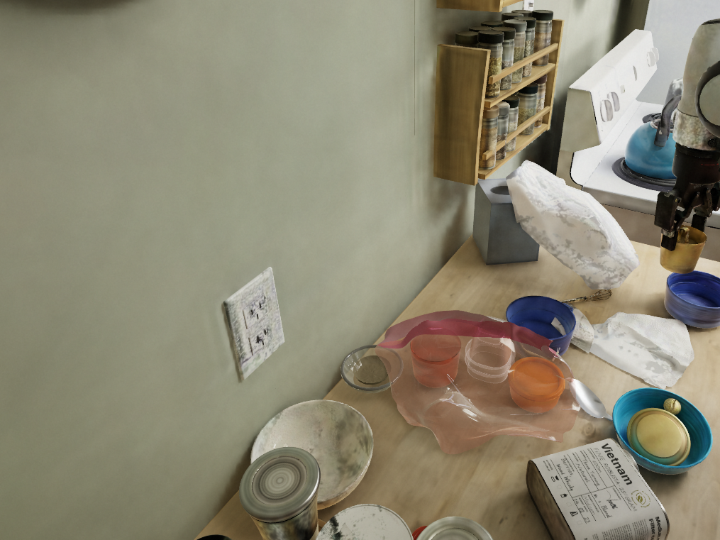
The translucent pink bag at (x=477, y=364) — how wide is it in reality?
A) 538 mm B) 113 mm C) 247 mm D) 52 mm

C) 247 mm

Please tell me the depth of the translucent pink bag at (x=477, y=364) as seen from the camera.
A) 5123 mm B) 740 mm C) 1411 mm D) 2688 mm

B) 740 mm

